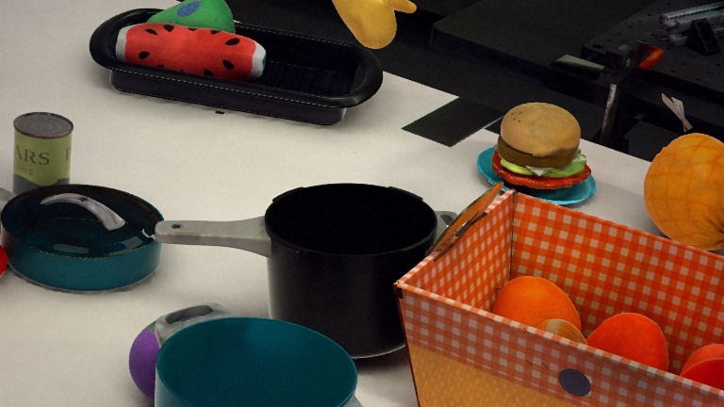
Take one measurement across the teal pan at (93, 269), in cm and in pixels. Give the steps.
Physical size: about 10.2 cm
Opposite edges: (6, 253), (155, 270)
Size in the image = sqrt((155 - 6)^2 + (270 - 253)^2) = 150 px
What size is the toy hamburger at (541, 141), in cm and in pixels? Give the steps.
Physical size: about 7.3 cm
Opposite edges: (541, 102), (541, 189)
Size in the image = 189 - 102 = 87 px
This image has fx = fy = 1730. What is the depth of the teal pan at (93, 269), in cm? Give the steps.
Depth = focal length * physical size / size in the image = 1730 * 10.2 / 150 = 117.6 cm
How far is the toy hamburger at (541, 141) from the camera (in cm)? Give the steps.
Depth = focal length * physical size / size in the image = 1730 * 7.3 / 87 = 145.2 cm
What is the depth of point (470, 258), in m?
1.127
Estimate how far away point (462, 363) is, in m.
1.047
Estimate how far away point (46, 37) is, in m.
1.582
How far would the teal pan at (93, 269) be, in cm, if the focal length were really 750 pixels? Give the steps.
Depth = focal length * physical size / size in the image = 750 * 10.2 / 150 = 51.0 cm
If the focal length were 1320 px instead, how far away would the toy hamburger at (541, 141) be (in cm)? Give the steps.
Depth = focal length * physical size / size in the image = 1320 * 7.3 / 87 = 110.8 cm
